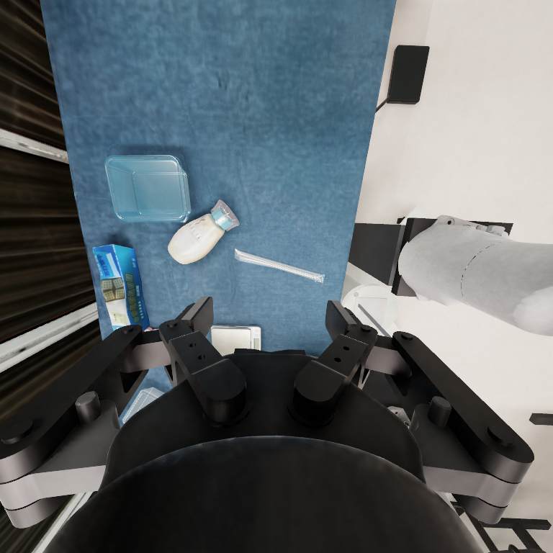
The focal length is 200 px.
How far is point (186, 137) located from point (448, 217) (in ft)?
1.793

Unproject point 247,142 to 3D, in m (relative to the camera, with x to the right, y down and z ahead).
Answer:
(-0.057, -0.263, 0.397)

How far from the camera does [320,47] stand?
356 mm

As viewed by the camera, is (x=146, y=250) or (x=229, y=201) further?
(x=146, y=250)

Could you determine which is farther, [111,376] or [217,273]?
[217,273]

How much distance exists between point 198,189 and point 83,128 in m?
0.239

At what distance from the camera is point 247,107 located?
38.1 centimetres

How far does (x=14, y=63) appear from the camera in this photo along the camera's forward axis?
1.382 ft

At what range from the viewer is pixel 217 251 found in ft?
1.496

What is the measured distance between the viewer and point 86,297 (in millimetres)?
592

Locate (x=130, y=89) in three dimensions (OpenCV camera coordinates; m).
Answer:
(-0.271, -0.347, 0.376)

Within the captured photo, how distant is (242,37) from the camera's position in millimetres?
353

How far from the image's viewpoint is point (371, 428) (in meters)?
0.057

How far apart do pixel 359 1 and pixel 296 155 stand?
0.822 feet

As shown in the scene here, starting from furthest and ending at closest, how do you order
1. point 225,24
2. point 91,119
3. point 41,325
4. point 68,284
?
point 68,284 > point 41,325 > point 91,119 > point 225,24

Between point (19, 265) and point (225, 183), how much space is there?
1.673ft

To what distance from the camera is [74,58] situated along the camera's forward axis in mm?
364
